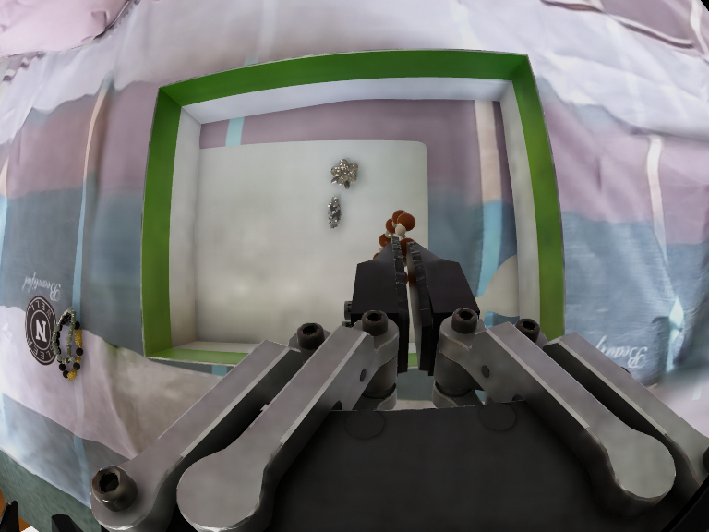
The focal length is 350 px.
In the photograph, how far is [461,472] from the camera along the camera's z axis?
3.9 cm

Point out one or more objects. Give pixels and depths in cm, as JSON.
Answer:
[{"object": "green bead bracelet", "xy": [56, 326], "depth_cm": 27.8}, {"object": "silver flower charm", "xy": [348, 170], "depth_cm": 26.2}]

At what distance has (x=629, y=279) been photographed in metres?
0.238

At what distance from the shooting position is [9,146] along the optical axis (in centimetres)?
30.4

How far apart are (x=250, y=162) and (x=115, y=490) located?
281mm

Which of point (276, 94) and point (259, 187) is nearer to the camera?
point (276, 94)

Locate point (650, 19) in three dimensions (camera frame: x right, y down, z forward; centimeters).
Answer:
(38.2, -31.8, 25.1)

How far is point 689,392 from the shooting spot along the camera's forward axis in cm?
22.7

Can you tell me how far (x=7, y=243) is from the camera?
30.7 centimetres

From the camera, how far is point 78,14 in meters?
0.248

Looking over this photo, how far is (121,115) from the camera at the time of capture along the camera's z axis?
0.948 feet

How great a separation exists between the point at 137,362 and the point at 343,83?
1.005ft

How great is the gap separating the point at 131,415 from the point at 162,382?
0.055 meters

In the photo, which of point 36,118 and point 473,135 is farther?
point 36,118

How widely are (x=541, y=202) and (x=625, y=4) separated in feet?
1.207

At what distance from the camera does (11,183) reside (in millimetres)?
302

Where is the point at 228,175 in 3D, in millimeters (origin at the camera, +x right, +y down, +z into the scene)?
(-108, -78, 278)

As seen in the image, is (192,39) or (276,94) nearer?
(276,94)
